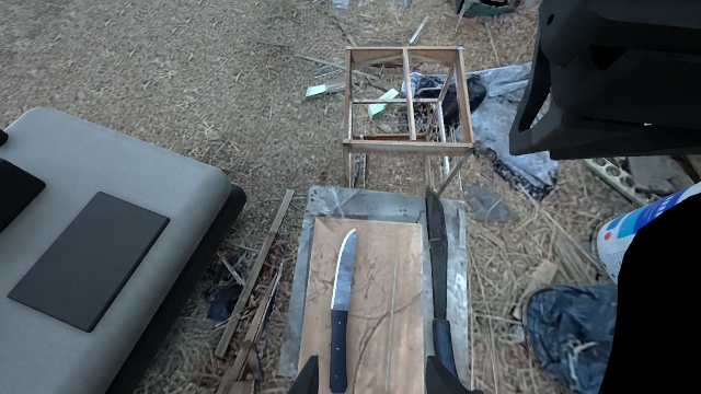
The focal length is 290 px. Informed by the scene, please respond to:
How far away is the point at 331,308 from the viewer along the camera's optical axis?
0.462 metres

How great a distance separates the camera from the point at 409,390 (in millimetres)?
436

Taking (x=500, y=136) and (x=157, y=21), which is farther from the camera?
(x=157, y=21)

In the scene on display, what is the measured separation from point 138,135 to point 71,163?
312 mm

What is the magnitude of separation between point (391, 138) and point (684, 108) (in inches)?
30.67

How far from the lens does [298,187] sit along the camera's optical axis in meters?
0.798

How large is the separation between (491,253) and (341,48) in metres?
0.844

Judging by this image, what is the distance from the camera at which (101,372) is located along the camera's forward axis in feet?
1.425

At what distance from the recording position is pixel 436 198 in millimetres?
559

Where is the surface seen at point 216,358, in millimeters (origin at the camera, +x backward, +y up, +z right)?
(-606, -339, -282)

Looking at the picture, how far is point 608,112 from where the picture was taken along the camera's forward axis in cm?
7.9

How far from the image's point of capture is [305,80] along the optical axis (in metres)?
0.974

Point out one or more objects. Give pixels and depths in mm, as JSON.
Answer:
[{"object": "dark scrap", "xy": [218, 290], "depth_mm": 652}, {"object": "steel knife", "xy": [337, 340], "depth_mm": 441}, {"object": "wooden block", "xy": [377, 240], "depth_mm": 504}, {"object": "perforated strip", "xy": [643, 194], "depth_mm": 846}, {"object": "large black-handled knife", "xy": [445, 351], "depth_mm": 460}]

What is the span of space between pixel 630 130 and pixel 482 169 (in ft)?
2.790

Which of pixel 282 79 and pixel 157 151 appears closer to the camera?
pixel 157 151

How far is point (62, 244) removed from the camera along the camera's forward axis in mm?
482

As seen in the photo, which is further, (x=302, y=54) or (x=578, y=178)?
(x=302, y=54)

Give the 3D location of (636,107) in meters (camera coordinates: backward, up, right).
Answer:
(-0.077, 0.024, 0.076)
